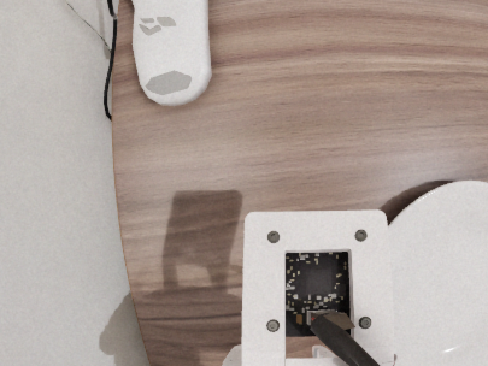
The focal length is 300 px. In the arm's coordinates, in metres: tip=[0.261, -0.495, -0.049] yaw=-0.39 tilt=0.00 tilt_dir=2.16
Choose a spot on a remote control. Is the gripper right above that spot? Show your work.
Remote control: pixel (165, 33)
Going straight down, the gripper lands at: (285, 323)
Error right in the picture: about -0.085 m
Error up in the picture: about 0.207 m
Picture right, in the arm's axes = (cos(yaw), sin(yaw)) = (cos(-0.39), sin(-0.39)) = (0.925, -0.380)
Picture up, in the arm's axes = (-sin(yaw), cos(yaw)) = (0.380, 0.925)
Move = error right * picture right + error up * picture up = -0.085 * (0.925, -0.380) + 0.207 * (0.380, 0.925) = (0.000, 0.224) m
New position = tip + move = (0.261, -0.495) + (0.000, 0.224) = (0.261, -0.271) m
Length of the move = sqrt(0.000^2 + 0.224^2) = 0.224 m
Lined up (within 0.02 m)? 0.224 >= 0.02, so no
